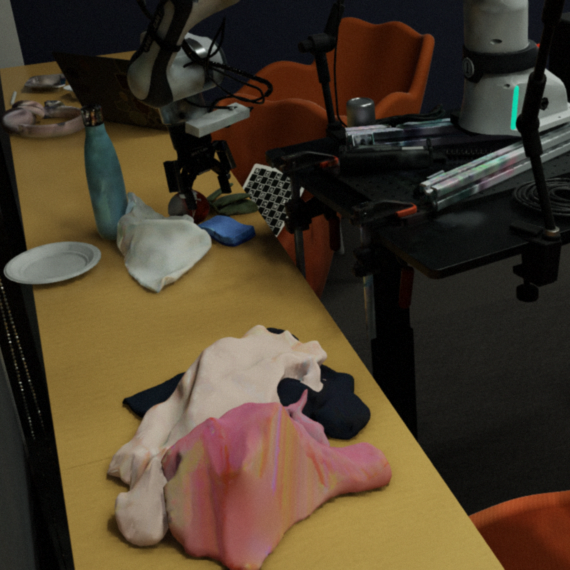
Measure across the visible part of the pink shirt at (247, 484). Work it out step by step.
Physical size ≈ 24.0 cm
Endpoints: (172, 535), (324, 433)
Size in pixels = √((324 − 172)² + (535 − 433)²) = 183 px
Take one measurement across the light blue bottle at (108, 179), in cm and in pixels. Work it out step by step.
Physical size ≈ 6.7 cm
Endpoints: (87, 184), (123, 177)
Size in pixels = √((123 − 87)² + (184 − 177)²) = 37 px
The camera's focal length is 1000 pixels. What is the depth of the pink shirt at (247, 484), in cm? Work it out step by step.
Distance from the camera = focal length × physical size / size in pixels = 1000 × 24.0 / 183 = 131.1 cm
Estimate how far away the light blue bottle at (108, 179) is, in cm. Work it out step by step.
Distance from the camera = focal length × physical size / size in pixels = 1000 × 6.7 / 37 = 181.1 cm
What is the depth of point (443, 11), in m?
3.66
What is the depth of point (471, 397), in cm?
276.4
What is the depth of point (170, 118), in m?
1.87
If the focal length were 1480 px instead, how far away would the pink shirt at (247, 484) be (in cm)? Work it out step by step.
Distance from the camera = focal length × physical size / size in pixels = 1480 × 24.0 / 183 = 194.1 cm
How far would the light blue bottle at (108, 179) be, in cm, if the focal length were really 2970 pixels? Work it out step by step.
Distance from the camera = focal length × physical size / size in pixels = 2970 × 6.7 / 37 = 537.8 cm
